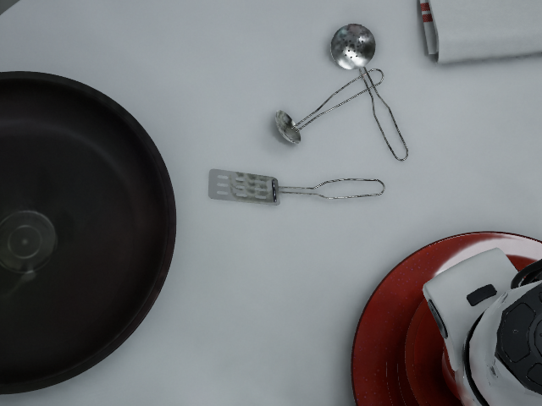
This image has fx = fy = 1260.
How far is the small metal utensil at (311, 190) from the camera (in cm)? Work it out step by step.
True span ≈ 16.4 cm
Edge pixels: (208, 184), (374, 195)
Span in the image = √((374 − 208)² + (195 − 184)²) = 166 px
Depth = focal length × true span / span in the image = 1260 × 16.4 / 166 = 124.5 cm
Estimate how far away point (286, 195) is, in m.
1.24
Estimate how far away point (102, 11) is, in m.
1.30
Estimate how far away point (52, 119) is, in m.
1.25
